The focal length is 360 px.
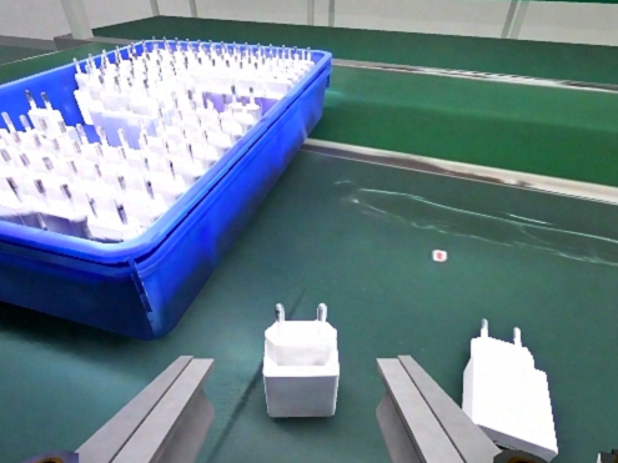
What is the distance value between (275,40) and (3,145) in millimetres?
911

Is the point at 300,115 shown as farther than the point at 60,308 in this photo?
Yes

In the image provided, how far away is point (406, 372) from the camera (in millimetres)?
116

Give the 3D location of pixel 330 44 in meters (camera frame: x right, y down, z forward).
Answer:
(0.059, -0.521, 0.997)

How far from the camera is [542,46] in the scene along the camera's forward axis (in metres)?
0.99

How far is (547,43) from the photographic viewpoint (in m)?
1.03

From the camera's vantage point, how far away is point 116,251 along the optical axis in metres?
0.18

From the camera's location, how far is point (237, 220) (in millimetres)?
312

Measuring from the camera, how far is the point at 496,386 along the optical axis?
0.19m

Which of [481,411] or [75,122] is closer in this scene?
[481,411]

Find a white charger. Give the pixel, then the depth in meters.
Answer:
(287, 389), 0.182 meters

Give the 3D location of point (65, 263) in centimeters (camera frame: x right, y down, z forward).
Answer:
(-13.4, 1.8, 19.7)

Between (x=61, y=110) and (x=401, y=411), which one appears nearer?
(x=401, y=411)

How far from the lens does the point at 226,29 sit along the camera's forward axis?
1174mm

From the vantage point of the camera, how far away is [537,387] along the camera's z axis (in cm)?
19.1

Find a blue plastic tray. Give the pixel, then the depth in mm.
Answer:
[110, 253], 182 mm

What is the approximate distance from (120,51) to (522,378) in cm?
61.0

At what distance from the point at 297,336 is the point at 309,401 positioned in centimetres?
4.4

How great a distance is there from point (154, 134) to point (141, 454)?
37.8 centimetres
